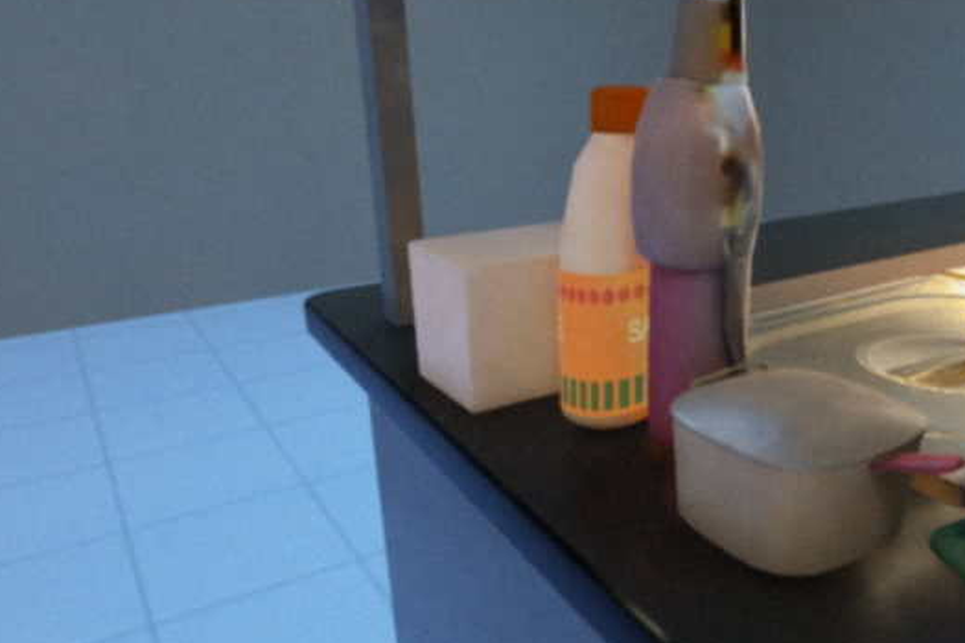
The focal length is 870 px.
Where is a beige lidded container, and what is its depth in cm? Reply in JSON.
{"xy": [792, 531], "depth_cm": 38.3}
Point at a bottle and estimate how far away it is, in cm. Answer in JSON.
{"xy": [709, 242], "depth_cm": 45.8}
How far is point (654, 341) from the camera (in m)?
0.50
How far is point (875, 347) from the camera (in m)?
0.66
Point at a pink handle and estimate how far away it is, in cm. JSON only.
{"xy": [908, 459], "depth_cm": 37.6}
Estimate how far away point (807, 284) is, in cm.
82.8
